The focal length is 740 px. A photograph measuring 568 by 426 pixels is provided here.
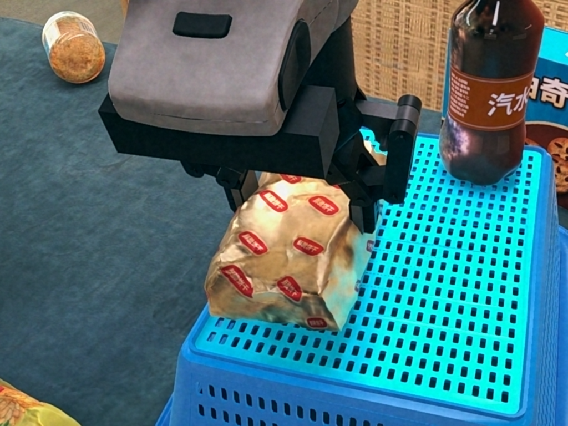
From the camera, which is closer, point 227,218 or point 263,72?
point 263,72

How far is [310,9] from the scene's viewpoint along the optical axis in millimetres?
270

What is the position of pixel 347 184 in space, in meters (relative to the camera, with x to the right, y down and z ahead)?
(0.034, -0.015, 0.393)

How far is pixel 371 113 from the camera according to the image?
357 millimetres

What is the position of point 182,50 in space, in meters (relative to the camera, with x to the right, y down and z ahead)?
(-0.036, -0.058, 0.262)

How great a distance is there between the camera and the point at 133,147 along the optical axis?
30.3 centimetres

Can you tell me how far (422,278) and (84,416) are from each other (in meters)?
0.26

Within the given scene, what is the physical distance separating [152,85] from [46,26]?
29.73 inches

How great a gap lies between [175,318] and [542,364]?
287 mm

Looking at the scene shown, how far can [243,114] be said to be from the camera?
0.832 feet

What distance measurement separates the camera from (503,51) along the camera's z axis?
1.516 feet

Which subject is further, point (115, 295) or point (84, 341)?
point (115, 295)

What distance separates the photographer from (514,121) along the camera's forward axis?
0.50 m

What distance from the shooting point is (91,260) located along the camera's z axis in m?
0.66

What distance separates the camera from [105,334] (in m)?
0.58

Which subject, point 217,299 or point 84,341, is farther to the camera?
point 84,341

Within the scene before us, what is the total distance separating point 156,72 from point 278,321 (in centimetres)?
18.5
